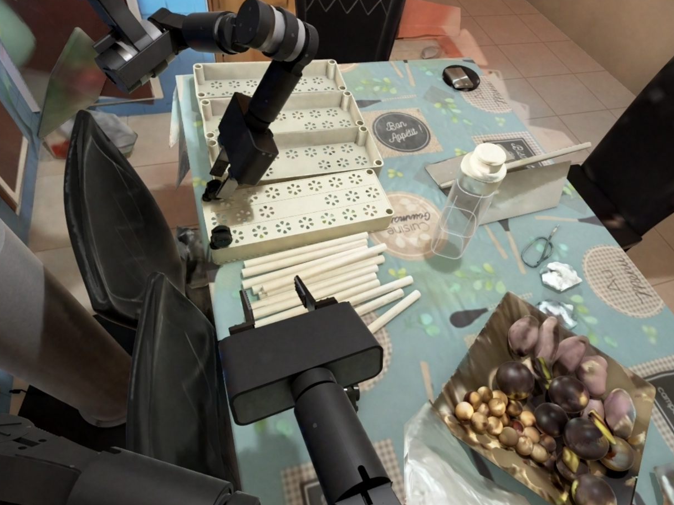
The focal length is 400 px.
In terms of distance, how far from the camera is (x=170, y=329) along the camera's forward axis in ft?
1.873

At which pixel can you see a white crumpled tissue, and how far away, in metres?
(560, 276), 0.797 metres

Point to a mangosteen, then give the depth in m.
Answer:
[582, 442], 0.579 m

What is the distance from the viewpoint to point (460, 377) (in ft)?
2.119

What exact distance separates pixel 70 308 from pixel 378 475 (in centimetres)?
74.9

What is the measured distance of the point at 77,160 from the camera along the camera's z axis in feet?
2.081

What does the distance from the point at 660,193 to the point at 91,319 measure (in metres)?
1.652

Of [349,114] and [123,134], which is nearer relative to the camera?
[349,114]

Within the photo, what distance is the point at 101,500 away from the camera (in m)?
0.286

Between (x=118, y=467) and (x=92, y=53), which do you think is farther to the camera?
(x=92, y=53)

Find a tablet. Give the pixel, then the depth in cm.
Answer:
(519,184), 84.2 cm

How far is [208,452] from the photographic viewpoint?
1.931 ft

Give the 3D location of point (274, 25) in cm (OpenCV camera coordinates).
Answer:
(-7.8, -28.6, 50.2)

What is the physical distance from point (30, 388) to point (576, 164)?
2.015m

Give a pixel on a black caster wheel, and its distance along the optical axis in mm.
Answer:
[225, 238], 676 mm

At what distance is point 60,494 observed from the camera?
0.301 metres

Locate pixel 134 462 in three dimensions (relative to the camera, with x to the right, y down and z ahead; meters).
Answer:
(-0.155, 0.161, 0.308)

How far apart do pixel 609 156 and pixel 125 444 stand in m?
1.819

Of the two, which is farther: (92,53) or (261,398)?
(92,53)

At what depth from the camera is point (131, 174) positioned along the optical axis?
2.627ft

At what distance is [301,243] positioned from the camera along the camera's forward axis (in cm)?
77.4
